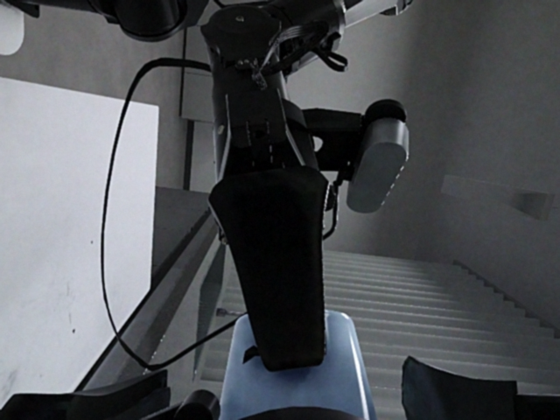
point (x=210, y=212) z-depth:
71.4 inches.
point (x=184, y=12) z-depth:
13.0 inches.
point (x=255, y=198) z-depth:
4.9 inches.
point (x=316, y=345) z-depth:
4.4 inches.
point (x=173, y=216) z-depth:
62.6 inches.
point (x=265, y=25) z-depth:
8.9 inches.
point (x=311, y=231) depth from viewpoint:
4.8 inches.
